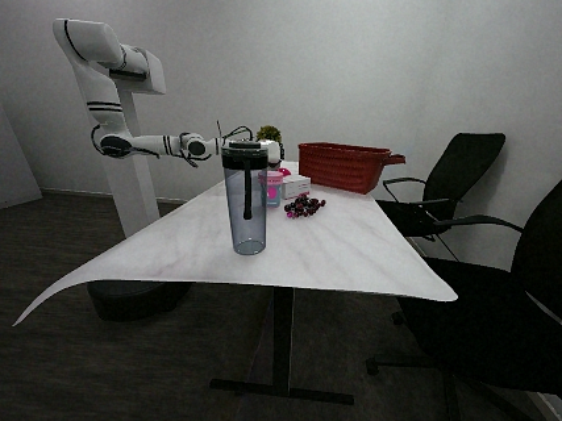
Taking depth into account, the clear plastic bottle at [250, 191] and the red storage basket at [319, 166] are 584 mm apart.
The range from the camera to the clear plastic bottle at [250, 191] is 346 mm.
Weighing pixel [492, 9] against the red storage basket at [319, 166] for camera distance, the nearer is the red storage basket at [319, 166].
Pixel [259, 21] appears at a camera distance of 1811 mm.
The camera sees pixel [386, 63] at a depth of 1719 mm.
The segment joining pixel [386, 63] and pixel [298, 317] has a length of 2148 mm.
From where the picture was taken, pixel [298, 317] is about 1112 mm away.
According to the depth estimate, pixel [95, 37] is 553 mm from the camera.
